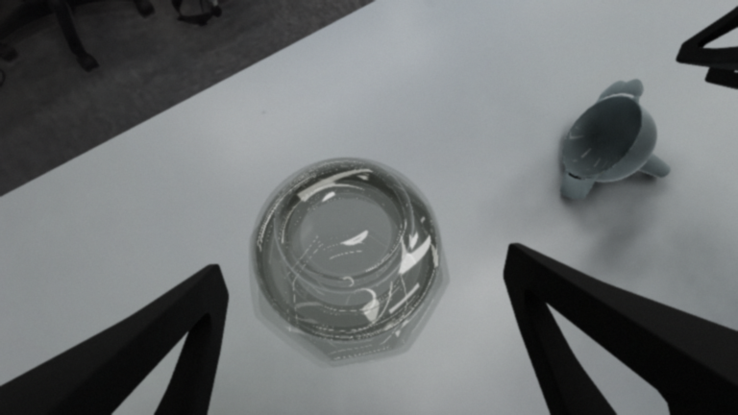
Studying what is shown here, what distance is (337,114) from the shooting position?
394 millimetres

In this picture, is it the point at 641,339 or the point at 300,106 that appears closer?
the point at 641,339

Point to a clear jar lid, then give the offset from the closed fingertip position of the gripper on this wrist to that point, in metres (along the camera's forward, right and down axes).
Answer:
(371, 258), offset (0.034, 0.002, 0.002)

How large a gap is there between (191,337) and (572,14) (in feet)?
1.759

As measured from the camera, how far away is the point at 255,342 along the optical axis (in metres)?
0.305

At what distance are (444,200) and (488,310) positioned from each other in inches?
4.21

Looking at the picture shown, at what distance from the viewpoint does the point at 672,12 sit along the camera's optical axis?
461 millimetres

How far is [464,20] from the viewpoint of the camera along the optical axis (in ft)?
1.477

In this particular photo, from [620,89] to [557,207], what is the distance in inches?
4.60

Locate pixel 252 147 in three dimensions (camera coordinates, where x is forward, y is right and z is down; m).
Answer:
(0.377, -0.118, -0.060)

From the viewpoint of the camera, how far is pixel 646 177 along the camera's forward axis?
37.1cm

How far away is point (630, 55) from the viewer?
1.421 feet

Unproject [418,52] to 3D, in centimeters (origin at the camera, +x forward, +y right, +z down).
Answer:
(43.0, 5.7, -17.8)

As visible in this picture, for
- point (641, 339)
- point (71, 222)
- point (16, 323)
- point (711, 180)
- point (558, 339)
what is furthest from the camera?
point (711, 180)

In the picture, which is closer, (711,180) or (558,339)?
(558,339)

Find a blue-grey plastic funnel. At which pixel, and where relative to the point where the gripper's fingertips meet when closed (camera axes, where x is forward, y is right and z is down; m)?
(607,154), offset (0.250, 0.236, -0.072)

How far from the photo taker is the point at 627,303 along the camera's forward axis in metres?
0.074

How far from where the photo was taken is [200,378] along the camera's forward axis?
98 mm

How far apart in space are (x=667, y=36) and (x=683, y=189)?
20.9 centimetres
